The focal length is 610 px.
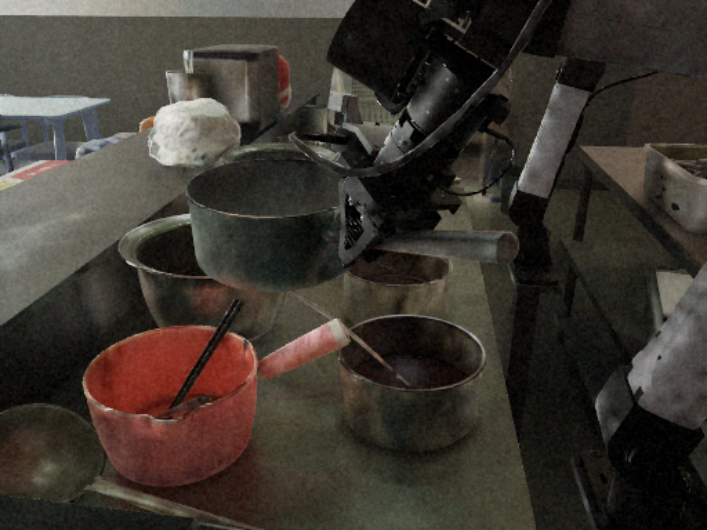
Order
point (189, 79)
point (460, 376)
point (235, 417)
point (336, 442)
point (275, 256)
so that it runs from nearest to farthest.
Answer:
point (275, 256) → point (235, 417) → point (336, 442) → point (460, 376) → point (189, 79)

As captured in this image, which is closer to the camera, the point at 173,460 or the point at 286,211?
the point at 173,460

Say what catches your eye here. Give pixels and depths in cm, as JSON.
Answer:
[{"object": "white bag", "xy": [191, 131], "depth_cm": 135.6}]

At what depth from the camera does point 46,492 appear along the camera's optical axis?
0.633 metres

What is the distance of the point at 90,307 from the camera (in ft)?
2.957

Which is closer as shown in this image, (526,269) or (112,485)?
(112,485)

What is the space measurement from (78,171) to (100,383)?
2.565 feet

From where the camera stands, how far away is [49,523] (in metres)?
0.519

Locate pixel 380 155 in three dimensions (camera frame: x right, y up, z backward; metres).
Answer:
(0.022, 0.090, -0.502)

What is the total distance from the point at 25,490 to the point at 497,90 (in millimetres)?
595

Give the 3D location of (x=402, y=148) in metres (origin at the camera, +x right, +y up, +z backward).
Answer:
(0.038, 0.091, -0.478)

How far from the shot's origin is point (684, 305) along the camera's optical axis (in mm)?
496

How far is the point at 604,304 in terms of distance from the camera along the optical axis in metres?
1.845

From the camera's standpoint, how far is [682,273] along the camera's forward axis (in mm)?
1714

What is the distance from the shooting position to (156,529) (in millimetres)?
515

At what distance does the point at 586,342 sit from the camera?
2284 mm

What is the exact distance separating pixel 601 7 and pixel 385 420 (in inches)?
18.08

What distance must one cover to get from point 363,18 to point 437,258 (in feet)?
2.058
